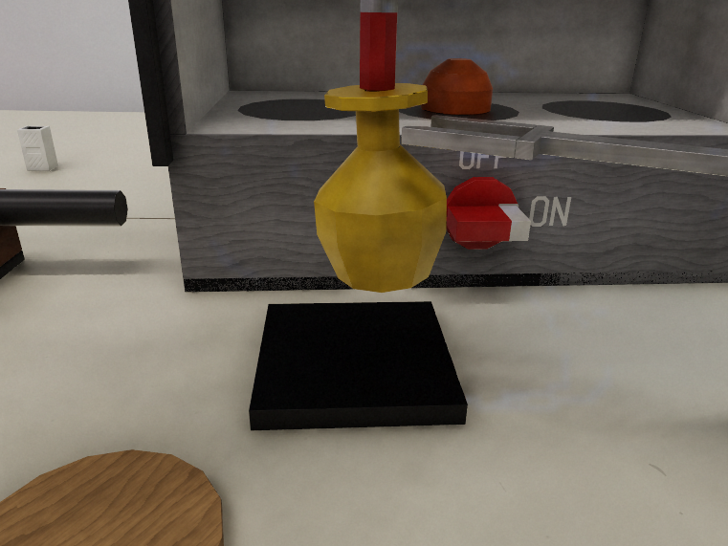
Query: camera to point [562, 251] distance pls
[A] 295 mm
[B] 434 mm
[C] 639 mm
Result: A
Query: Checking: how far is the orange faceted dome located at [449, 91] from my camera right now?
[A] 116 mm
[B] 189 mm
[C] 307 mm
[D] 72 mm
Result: C
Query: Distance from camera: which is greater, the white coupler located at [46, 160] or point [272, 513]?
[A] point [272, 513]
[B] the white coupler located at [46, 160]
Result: B
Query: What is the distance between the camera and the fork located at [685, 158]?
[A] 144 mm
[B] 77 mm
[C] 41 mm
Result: A
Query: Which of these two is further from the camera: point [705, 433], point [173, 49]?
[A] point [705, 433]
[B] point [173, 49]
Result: B
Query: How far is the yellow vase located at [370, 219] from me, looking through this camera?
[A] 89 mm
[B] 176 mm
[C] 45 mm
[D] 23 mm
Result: B
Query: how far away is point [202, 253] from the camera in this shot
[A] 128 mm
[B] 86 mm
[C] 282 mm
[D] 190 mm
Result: C
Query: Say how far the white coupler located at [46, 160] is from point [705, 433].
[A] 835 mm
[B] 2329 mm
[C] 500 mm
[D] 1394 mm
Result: C
